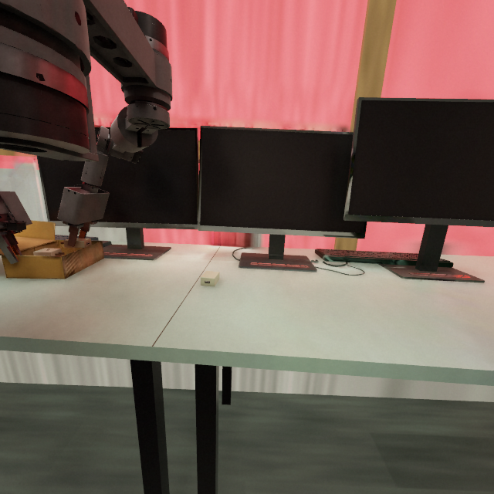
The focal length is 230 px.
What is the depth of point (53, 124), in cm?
14.3
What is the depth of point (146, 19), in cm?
32.2
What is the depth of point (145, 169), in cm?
69.6
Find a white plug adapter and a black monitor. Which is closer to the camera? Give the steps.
White plug adapter: at (211, 276), depth ≈ 53.9 cm
Black monitor: at (259, 192), depth ≈ 65.8 cm
Compare the depths: 53.9 < 65.8
Closer to the camera: white plug adapter
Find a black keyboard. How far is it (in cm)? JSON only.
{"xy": [403, 261], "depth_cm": 72.5}
